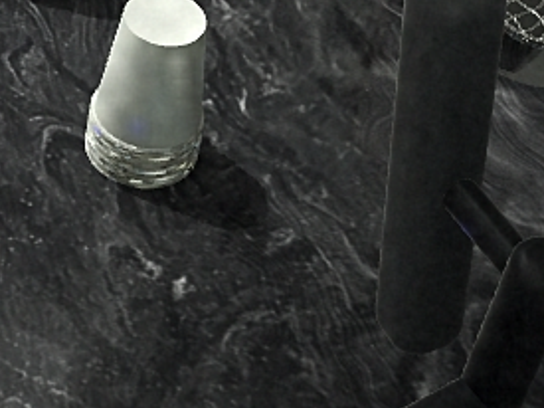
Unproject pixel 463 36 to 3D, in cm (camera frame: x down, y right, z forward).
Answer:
(-5.4, 6.2, 58.5)

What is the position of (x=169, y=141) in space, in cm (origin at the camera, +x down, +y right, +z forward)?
(-4.3, -7.1, 125.8)

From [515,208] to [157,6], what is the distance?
0.31m

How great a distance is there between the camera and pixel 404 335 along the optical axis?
2.236ft

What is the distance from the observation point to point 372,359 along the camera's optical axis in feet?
3.99

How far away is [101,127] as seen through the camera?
4.146ft

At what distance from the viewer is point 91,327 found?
119.4cm

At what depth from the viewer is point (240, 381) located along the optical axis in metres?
1.19

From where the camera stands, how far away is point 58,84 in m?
1.34

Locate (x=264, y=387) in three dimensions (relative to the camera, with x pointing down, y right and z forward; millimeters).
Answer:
(119, -5, 1186)

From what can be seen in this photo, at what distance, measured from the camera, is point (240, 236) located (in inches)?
50.02

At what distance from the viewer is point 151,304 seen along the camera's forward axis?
1.22m

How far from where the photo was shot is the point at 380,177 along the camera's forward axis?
1.33 metres
